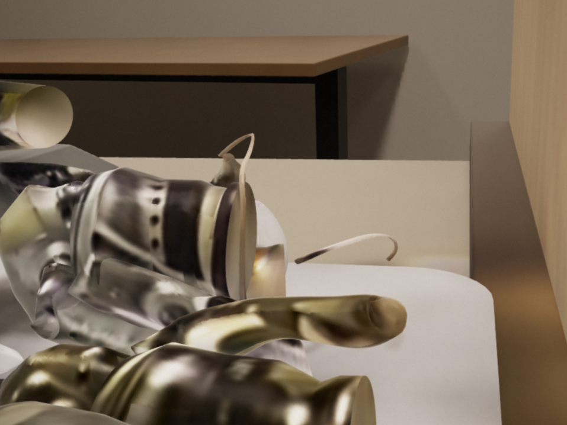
Quick one: depth of the spot at pixel x=221, y=403?
(A) 157 mm
(B) 88 mm
(C) 279 mm
(D) 49 mm
A
Let me know the depth of the spot at pixel x=50, y=361.
(A) 178 mm
(B) 330 mm
A
The spot at pixel x=204, y=307 is further than the spot at pixel x=140, y=386 by how much?
(A) 42 mm
(B) 153 mm
(C) 22 mm
(D) 80 mm
D
What is the true 3D distance from the spot at pixel x=391, y=376 to the spot at pixel x=361, y=246?
(A) 571 mm
(B) 996 mm
(C) 1737 mm
(D) 327 mm
D
As seen in the photo, which lies farther from the camera: the spot at pixel x=361, y=246 or the spot at pixel x=103, y=408?
(A) the spot at pixel x=103, y=408
(B) the spot at pixel x=361, y=246
B
